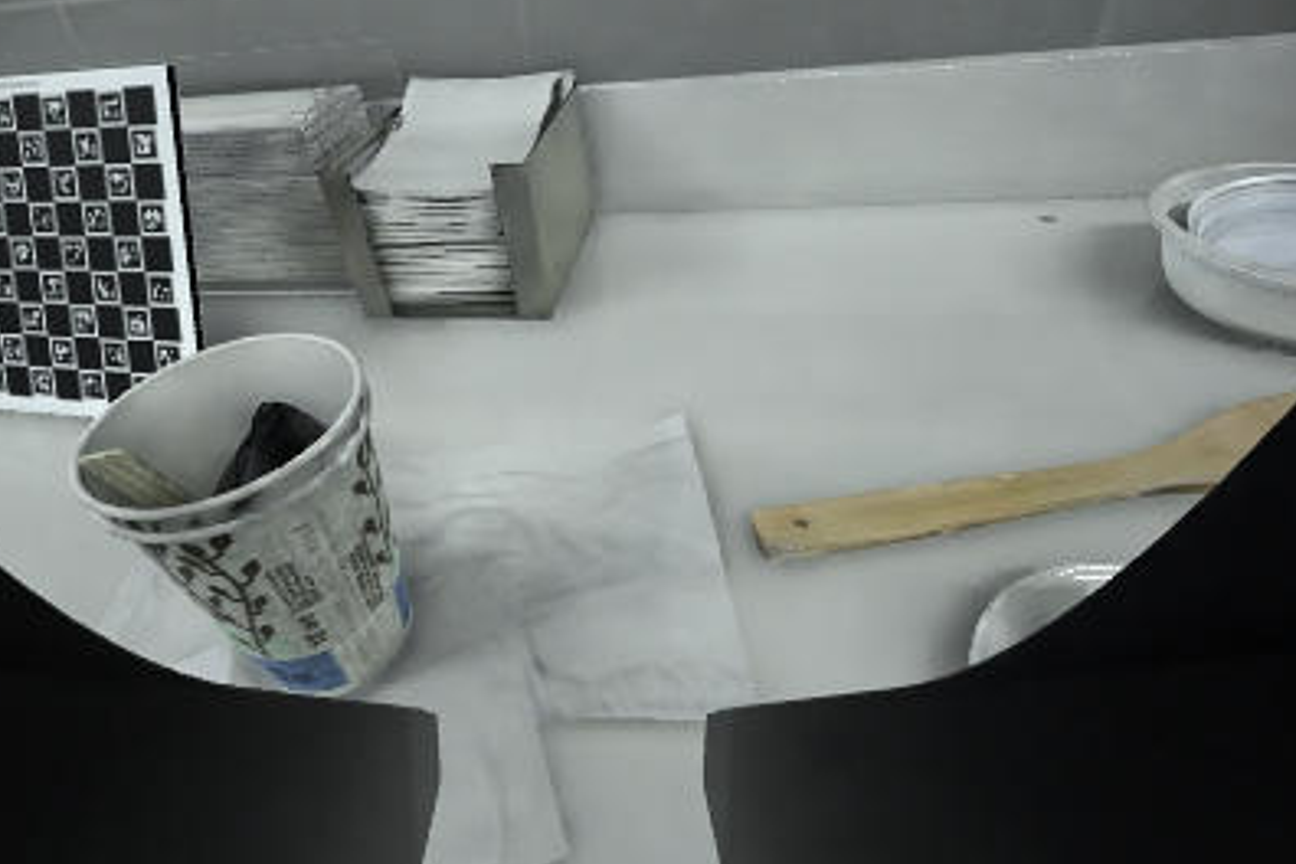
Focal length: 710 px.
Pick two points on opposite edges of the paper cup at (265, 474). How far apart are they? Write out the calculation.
Real size: about 13.0 cm
Opposite edges: (152, 373), (412, 604)
Apparent size = sqrt((412 - 152)^2 + (604 - 373)^2) = 348 px
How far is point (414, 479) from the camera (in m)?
0.370
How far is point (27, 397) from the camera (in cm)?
46.0
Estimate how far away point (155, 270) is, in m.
0.413
